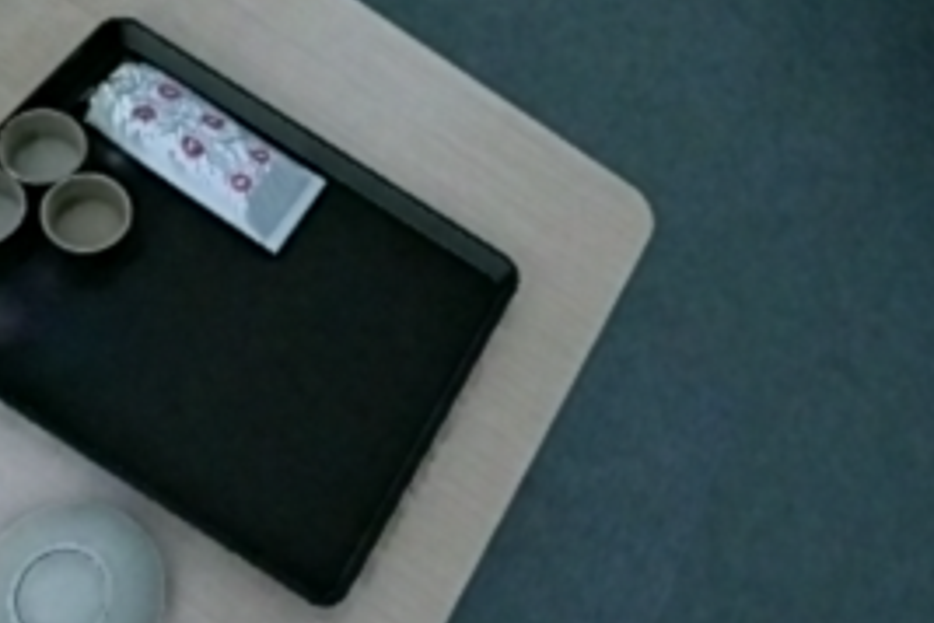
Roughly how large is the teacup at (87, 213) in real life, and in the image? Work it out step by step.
True size ~ 6.4 cm
Endpoints: (87, 175), (87, 268)
Apparent size = 268 - 175 = 93 px
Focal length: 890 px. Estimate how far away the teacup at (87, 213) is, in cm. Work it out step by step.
Distance from the camera = focal length * true size / apparent size = 890 * 6.4 / 93 = 61.2 cm
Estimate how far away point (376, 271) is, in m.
0.661
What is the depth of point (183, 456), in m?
0.580
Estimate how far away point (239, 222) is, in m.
0.635
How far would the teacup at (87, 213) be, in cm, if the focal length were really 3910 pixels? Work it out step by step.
Distance from the camera = focal length * true size / apparent size = 3910 * 6.4 / 93 = 269.1 cm
